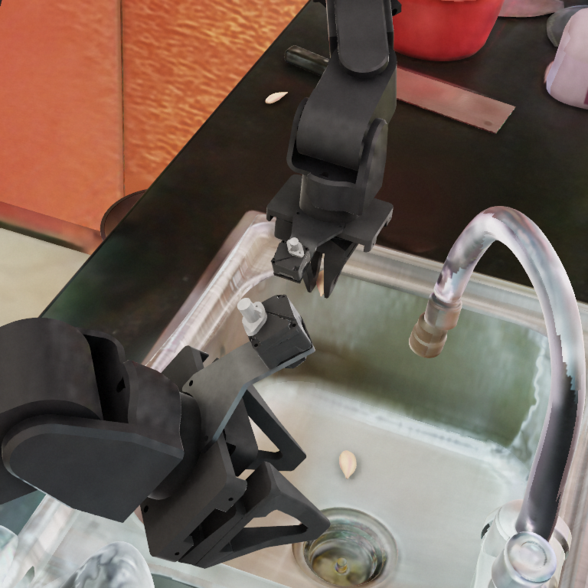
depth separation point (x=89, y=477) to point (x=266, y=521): 24.2 in
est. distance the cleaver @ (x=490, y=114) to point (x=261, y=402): 34.5 in
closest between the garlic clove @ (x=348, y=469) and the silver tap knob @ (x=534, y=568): The silver tap knob
